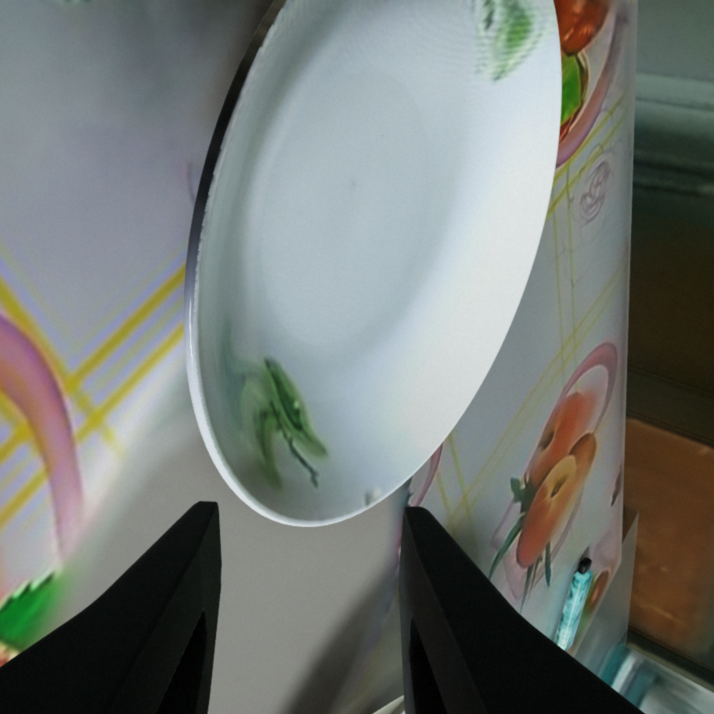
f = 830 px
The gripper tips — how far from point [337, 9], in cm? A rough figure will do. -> 12
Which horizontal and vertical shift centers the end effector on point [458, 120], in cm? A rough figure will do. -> right: 4 and up: 2
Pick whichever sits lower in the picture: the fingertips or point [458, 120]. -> the fingertips
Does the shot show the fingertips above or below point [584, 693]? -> above
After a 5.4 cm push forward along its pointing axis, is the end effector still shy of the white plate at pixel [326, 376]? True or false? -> true
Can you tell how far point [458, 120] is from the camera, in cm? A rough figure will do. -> 25
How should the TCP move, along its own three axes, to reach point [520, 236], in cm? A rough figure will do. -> right: 7, down: 2 and forward: 17
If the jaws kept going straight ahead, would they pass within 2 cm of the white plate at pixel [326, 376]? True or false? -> false
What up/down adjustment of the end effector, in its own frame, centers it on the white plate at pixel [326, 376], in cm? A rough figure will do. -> down: 4
